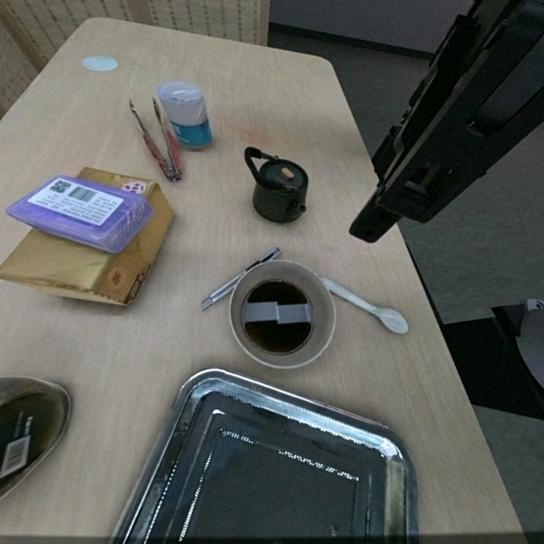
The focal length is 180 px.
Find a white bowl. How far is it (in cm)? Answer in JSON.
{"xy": [275, 333], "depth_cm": 22.2}
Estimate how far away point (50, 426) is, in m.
0.17
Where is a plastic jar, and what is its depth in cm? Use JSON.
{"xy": [193, 134], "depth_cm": 34.2}
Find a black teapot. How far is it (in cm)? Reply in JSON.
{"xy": [270, 195], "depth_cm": 27.6}
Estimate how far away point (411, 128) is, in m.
0.09
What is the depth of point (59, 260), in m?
0.18
